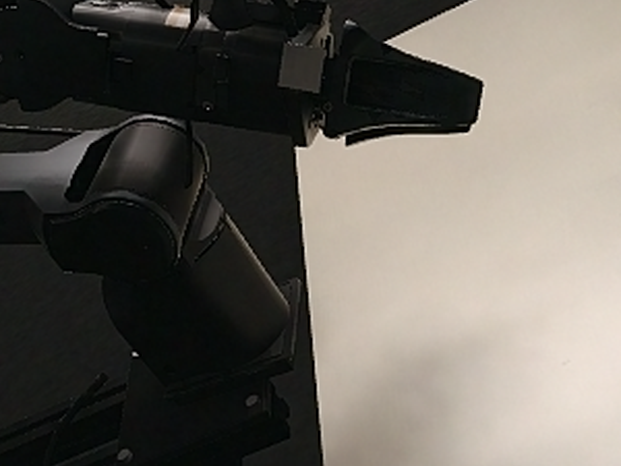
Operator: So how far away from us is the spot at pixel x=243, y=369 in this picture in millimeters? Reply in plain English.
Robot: About 615 mm.
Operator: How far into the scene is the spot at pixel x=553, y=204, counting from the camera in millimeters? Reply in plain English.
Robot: That's 636 mm.
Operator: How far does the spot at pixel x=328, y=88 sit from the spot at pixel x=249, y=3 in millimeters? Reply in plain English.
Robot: Somewhere around 76 mm.
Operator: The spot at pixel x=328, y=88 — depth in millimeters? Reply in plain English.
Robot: The camera is 458 mm from the spot at pixel x=328, y=88.
